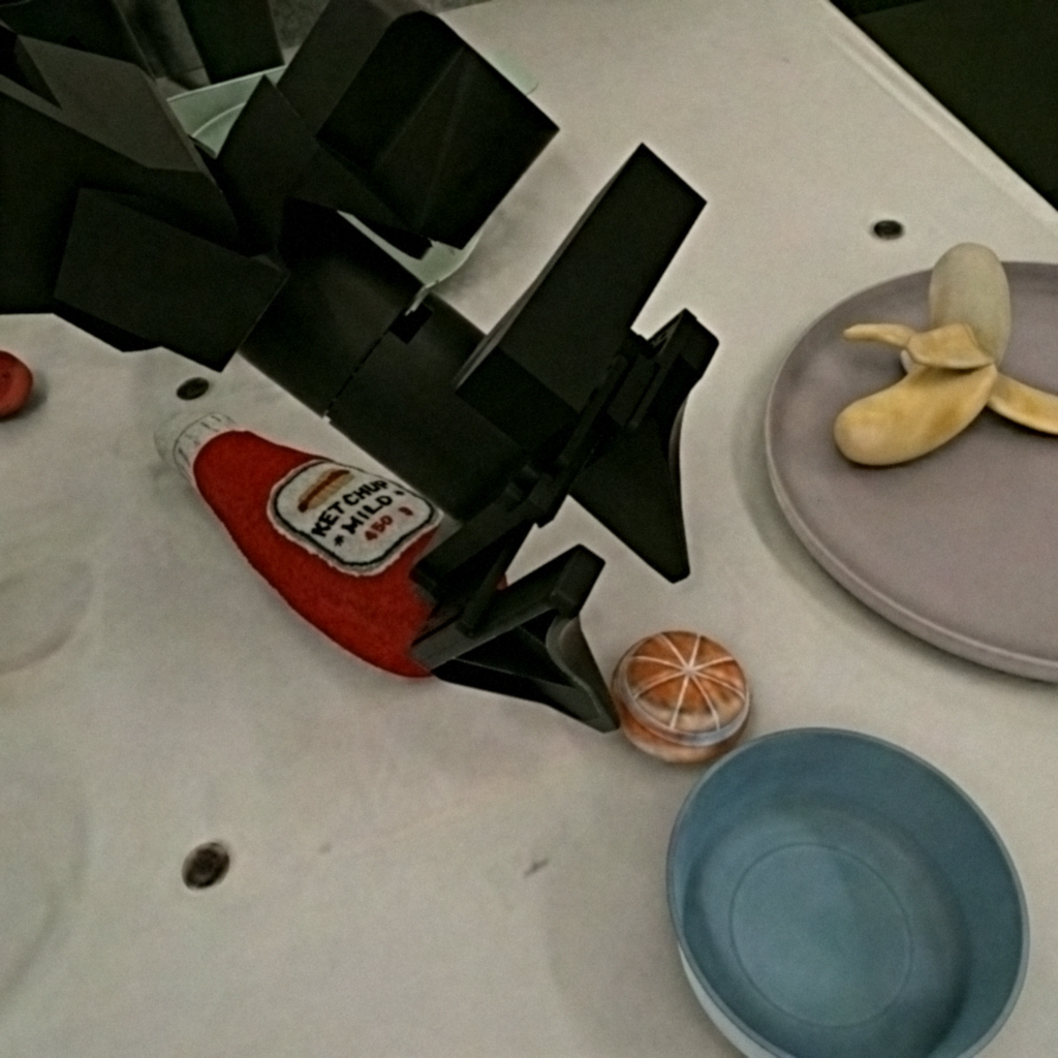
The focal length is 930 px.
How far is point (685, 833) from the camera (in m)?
0.33
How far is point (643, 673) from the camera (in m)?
0.38
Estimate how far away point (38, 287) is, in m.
0.23
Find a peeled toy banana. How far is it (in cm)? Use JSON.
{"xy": [982, 313], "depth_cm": 45.7}
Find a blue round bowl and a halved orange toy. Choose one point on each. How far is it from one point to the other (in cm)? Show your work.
Blue round bowl: pixel (797, 846), depth: about 36.4 cm
Halved orange toy: pixel (706, 714), depth: about 36.7 cm
Offset in the image plane: about 6.2 cm
Depth offset = 36.7 - 36.4 = 0.3 cm
Straight-line distance = sqrt(offset in the image plane^2 + depth offset^2) = sqrt(6.2^2 + 0.3^2) = 6.2 cm
